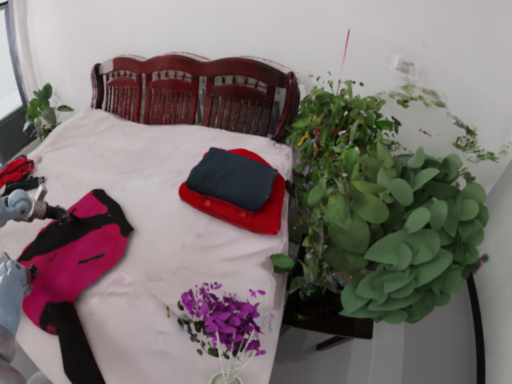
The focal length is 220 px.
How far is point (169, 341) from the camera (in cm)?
50.1
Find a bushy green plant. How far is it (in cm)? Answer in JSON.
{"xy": [370, 253], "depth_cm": 37.4}
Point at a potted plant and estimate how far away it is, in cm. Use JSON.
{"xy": [49, 117], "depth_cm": 150.6}
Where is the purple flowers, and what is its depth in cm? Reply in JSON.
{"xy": [213, 325], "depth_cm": 36.2}
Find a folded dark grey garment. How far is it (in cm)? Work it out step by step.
Position in the image: (215, 174)
Endpoints: (194, 166), (270, 192)
Size in the image = sqrt((270 - 194)^2 + (192 - 166)^2) = 80 px
True size ≈ 29.0 cm
Distance from the camera = focal length * true size / size in the image = 220 * 29.0 / 80 = 79.8 cm
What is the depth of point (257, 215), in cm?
74.6
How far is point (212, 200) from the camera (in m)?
0.78
